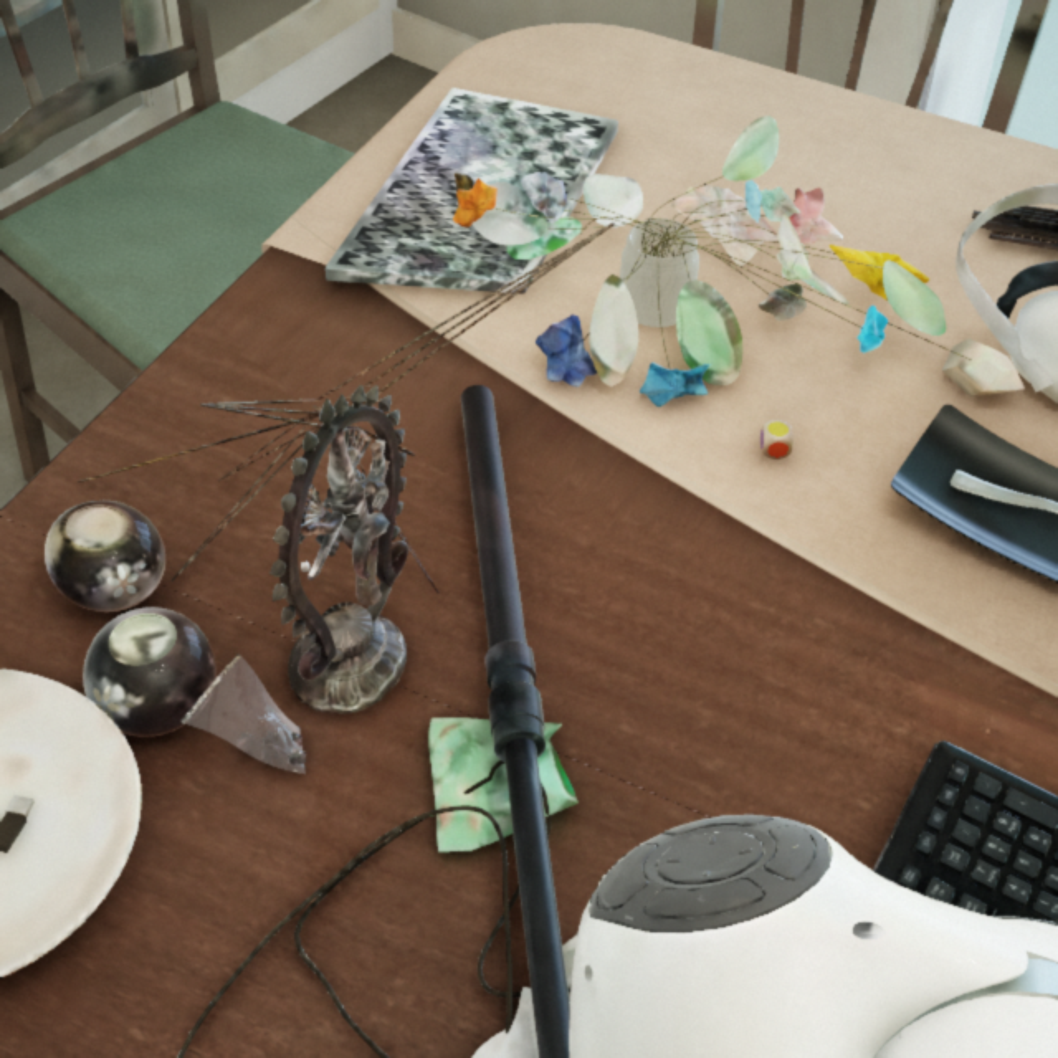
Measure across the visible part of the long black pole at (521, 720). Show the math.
Real span ≈ 3.1 cm
Endpoints: (491, 725), (543, 718)
Apparent span = √((543 - 491)² + (725 - 718)²) = 52 px
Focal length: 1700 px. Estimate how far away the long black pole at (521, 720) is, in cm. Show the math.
Depth = focal length · real span / apparent span = 1700 · 3.1 / 52 = 101.3 cm
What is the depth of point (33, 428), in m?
2.21
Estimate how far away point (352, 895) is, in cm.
98.0
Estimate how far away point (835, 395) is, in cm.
128.2
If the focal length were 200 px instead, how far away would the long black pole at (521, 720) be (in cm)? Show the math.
Depth = focal length · real span / apparent span = 200 · 3.1 / 52 = 11.9 cm
